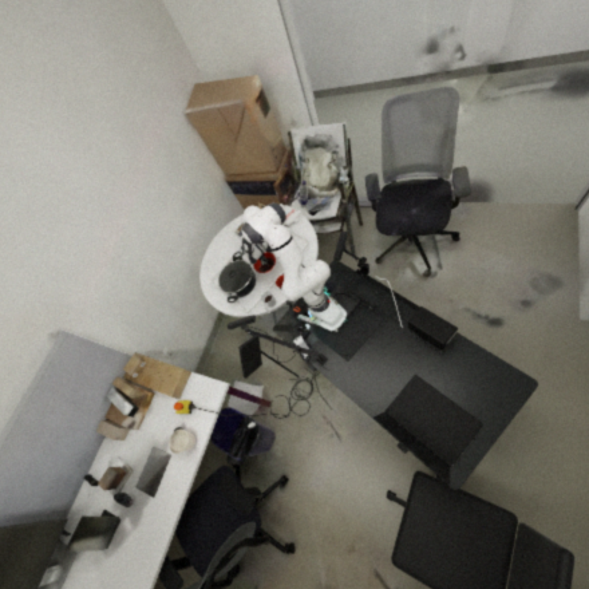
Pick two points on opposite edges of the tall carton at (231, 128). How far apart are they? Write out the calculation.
Actual size ≈ 57.5 cm
Edges: (202, 140), (272, 112)
Apparent size = √((272 - 202)² + (140 - 112)²) = 75 px
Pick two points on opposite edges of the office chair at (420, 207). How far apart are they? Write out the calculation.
Actual size ≈ 125.2 cm
Edges: (406, 93), (429, 276)
Apparent size = √((429 - 406)² + (276 - 93)²) = 184 px
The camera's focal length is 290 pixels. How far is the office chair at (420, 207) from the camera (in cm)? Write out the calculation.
Depth = focal length × actual size / apparent size = 290 × 125.2 / 184 = 197.3 cm
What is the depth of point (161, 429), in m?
1.794
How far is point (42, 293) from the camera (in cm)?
152.9
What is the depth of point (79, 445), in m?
1.757
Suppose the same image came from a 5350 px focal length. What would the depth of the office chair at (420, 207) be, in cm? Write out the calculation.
Depth = focal length × actual size / apparent size = 5350 × 125.2 / 184 = 3640.3 cm
